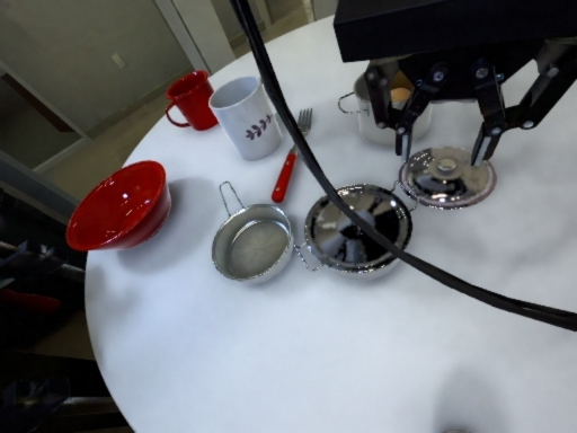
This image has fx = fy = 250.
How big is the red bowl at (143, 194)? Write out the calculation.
Actual size ≈ 15.0 cm
Edges: (70, 246), (166, 182)
Apparent size = √((166 − 70)² + (246 − 182)²) = 115 px
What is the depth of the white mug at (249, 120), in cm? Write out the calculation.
Actual size ≈ 12.6 cm
Edges: (229, 81), (267, 156)
Apparent size = √((267 − 229)² + (156 − 81)²) = 84 px
Depth = focal length × actual size ÷ apparent size = 250 × 12.6 ÷ 84 = 37.5 cm
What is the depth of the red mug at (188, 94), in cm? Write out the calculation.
Actual size ≈ 10.5 cm
Edges: (186, 75), (193, 128)
Apparent size = √((193 − 186)² + (128 − 75)²) = 53 px
Depth = focal length × actual size ÷ apparent size = 250 × 10.5 ÷ 53 = 49.5 cm
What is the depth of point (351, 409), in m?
0.193
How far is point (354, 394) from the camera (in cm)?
19.8
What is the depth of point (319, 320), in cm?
23.8
